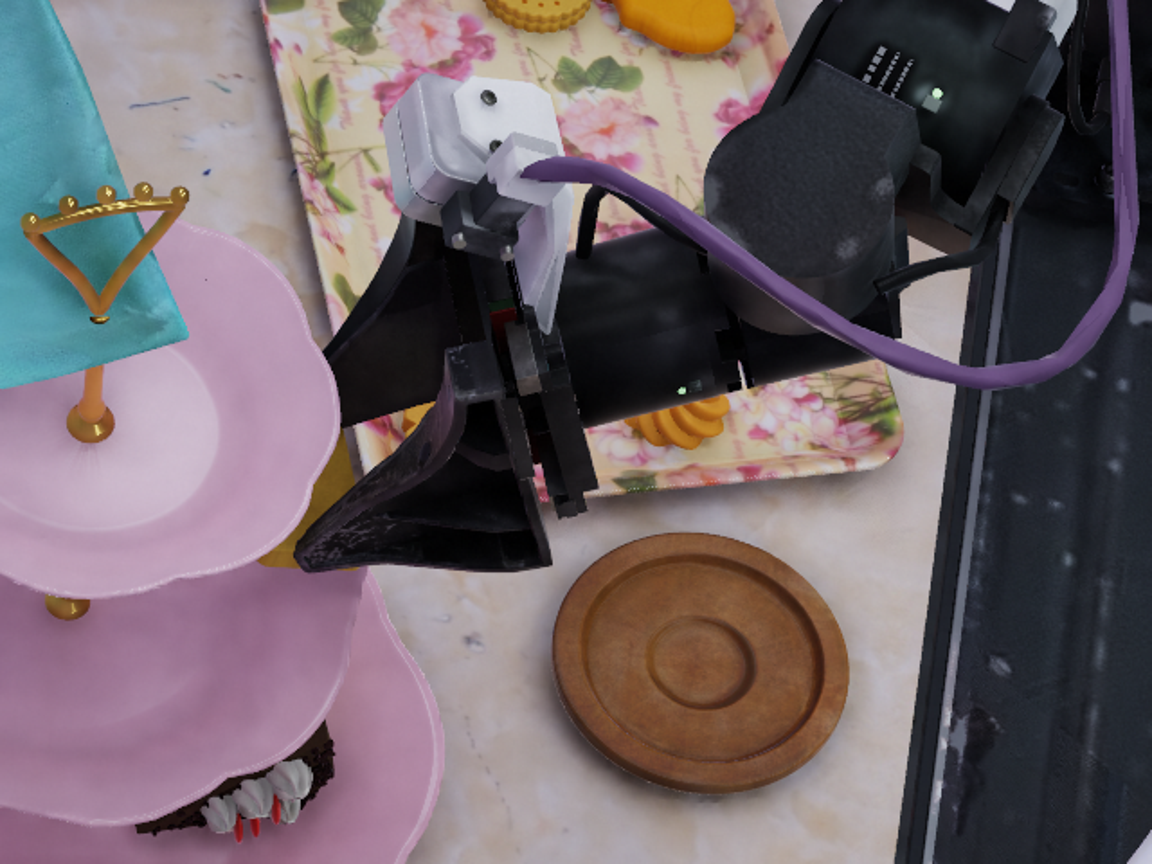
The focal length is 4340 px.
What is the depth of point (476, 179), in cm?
131.6
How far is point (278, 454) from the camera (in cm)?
138.6
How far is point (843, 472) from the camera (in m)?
1.676
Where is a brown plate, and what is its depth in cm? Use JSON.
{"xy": [722, 690], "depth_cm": 160.3}
